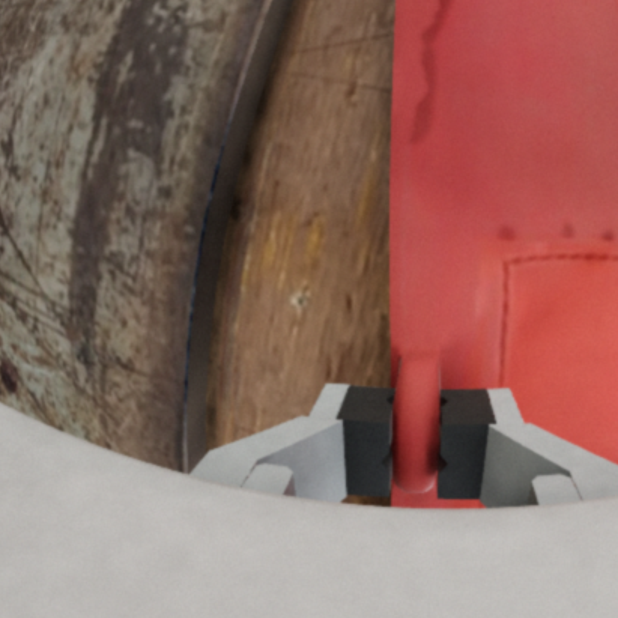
So how far away from us is the weathered notched plate at pixel x=81, y=48 in this picture?
[1] 6.6 centimetres [2] 2.2 centimetres [3] 3.8 centimetres [4] 11.5 centimetres
=> 4
How far is pixel x=176, y=18 from where the picture was taken?
[1] 10.5 centimetres [2] 15.4 centimetres
=> 1
Please report the distance between the lens and pixel x=121, y=426.
[1] 14.2 centimetres [2] 3.3 centimetres [3] 6.8 centimetres [4] 1.6 centimetres
=> 1
Work out which of pixel x=496, y=146 and pixel x=143, y=293 is closer to the camera.
[1] pixel x=143, y=293 [2] pixel x=496, y=146
=> 2
Taking depth into account, what's the distance between pixel x=342, y=296 and the weathered notched plate at pixel x=81, y=48?
[1] 12.3 centimetres [2] 23.9 centimetres [3] 46.4 centimetres
=> 1
What distance is pixel x=342, y=296 from the camera at?
[1] 6.8 centimetres [2] 25.1 centimetres [3] 13.1 centimetres
=> 3
